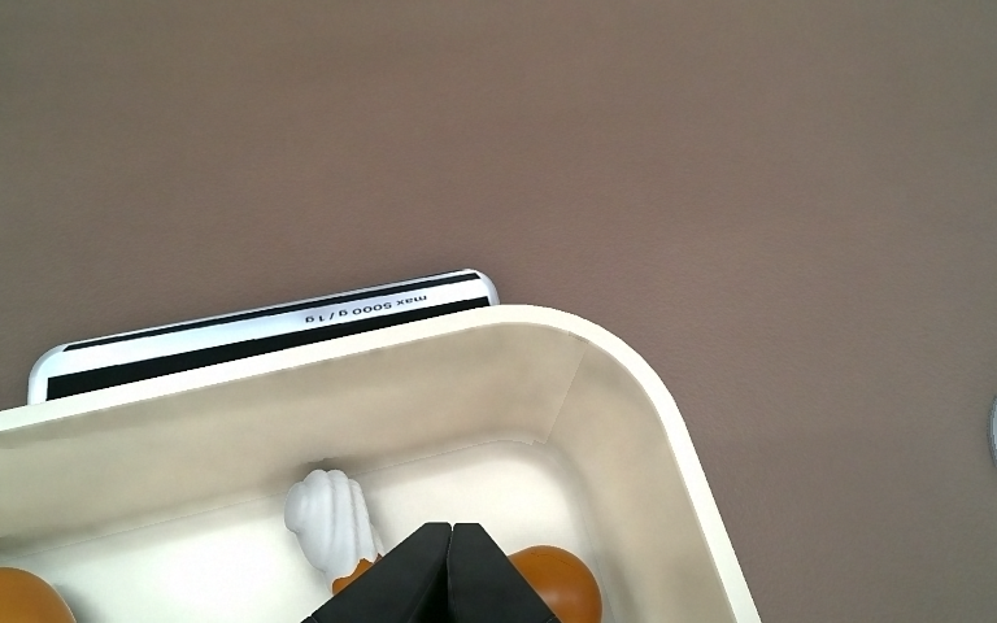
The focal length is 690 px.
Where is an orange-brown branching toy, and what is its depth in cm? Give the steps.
Pixel: (338, 510)
Endpoints: (301, 549), (365, 503)
Apparent size = √((365 − 301)² + (549 − 503)²) = 79 px
Physical size ≈ 1.8 cm
Distance = focal length × physical size / apparent size = 690 × 1.8 / 79 = 15.7 cm
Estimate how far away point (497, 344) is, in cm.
15.3
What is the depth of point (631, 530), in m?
0.159
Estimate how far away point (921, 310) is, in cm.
26.0
